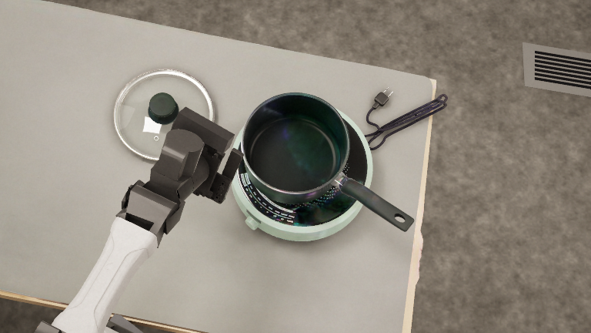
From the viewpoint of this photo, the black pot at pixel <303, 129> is six feet away.
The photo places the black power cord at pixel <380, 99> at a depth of six feet.
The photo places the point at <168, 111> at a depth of six feet.
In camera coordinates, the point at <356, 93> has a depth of six feet.
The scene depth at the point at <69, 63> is six feet.
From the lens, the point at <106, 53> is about six feet away.
